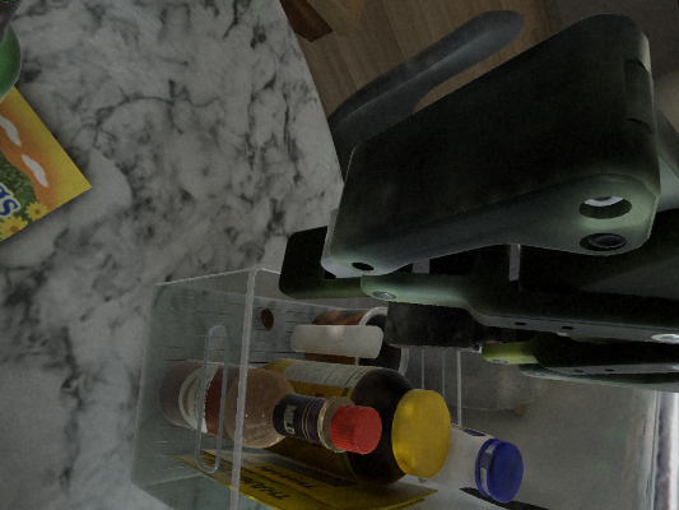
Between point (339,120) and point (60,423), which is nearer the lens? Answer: point (60,423)
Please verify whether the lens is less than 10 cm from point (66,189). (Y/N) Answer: N
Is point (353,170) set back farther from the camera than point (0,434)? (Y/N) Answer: N
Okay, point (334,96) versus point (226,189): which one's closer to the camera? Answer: point (226,189)
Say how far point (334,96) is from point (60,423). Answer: 159.2 cm
